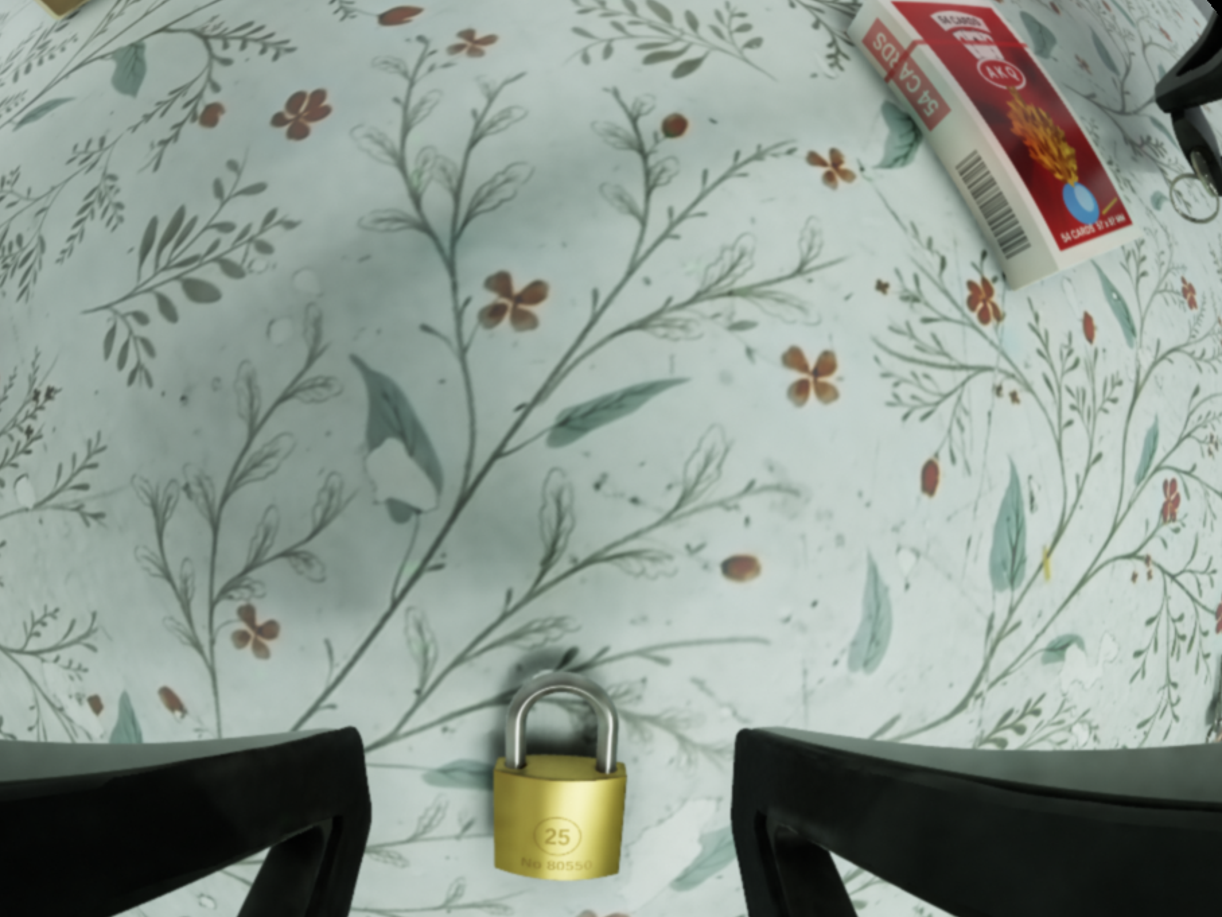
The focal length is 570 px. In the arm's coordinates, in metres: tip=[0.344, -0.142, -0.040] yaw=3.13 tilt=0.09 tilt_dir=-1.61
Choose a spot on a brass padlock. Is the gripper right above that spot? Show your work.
Brass padlock: pixel (564, 823)
Spot straight below the gripper: (554, 693)
Gap right in the image ≈ 0.002 m
Gap up in the image ≈ -0.022 m
Image right, in the arm's axes = (cos(yaw), sin(yaw)) = (cos(3.13), sin(3.13)) = (-1.000, 0.012)
Image up, in the arm's axes = (-sin(yaw), cos(yaw)) = (-0.012, -1.000)
Move = gap right × image right + gap up × image up = 0.002 × (-1.000, 0.012) + (-0.022) × (-0.012, -1.000) = (-0.002, 0.022) m
New position = tip + move = (0.344, -0.142) + (-0.002, 0.022) = (0.342, -0.120) m
Length of the move = √((-0.002)² + 0.022²) = 0.022 m
Lined up (within 0.02 m)? 0.022 ≥ 0.02, so no
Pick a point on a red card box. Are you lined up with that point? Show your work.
Red card box: pixel (984, 108)
Spot straight below the gripper: (554, 693)
Gap right in the image ≈ 0.106 m
Gap up in the image ≈ 0.134 m
Image right, in the arm's axes = (cos(yaw), sin(yaw)) = (cos(3.13), sin(3.13)) = (-1.000, 0.012)
Image up, in the arm's axes = (-sin(yaw), cos(yaw)) = (-0.012, -1.000)
Move = gap right × image right + gap up × image up = 0.106 × (-1.000, 0.012) + 0.134 × (-0.012, -1.000) = (-0.108, -0.133) m
New position = tip + move = (0.344, -0.142) + (-0.108, -0.133) = (0.236, -0.275) m
Length of the move = √((-0.108)² + (-0.133)²) = 0.171 m
Lined up (within 0.02 m)? 0.171 ≥ 0.02, so no
